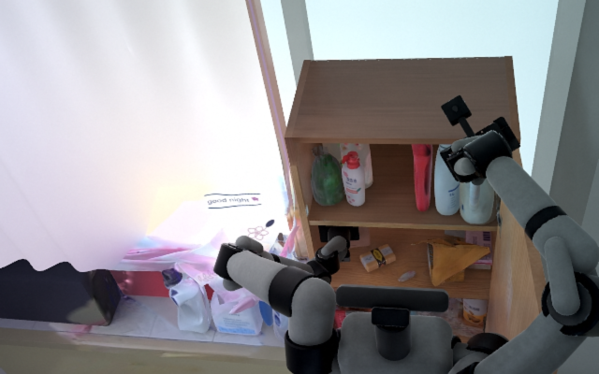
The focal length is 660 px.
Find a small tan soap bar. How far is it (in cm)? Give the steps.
Pixel: (376, 255)
Endpoints: (363, 264), (392, 251)
Apparent span = sqrt((392 - 363)^2 + (264 - 251)^2) = 32 px
Physical span ≈ 9.1 cm
Depth = focal length * physical span / apparent span = 660 * 9.1 / 32 = 187.7 cm
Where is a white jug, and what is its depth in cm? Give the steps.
Pixel: (192, 319)
Endpoints: (177, 307), (207, 298)
Apparent span = sqrt((207 - 177)^2 + (307 - 298)^2) = 31 px
Physical span ≈ 9.5 cm
Depth = focal length * physical span / apparent span = 660 * 9.5 / 31 = 202.3 cm
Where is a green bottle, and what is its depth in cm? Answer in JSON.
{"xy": [332, 193], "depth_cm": 164.0}
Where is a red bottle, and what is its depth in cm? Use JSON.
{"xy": [419, 168], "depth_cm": 154.1}
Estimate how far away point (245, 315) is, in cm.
204.3
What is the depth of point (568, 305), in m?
0.89
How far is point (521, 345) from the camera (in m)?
0.95
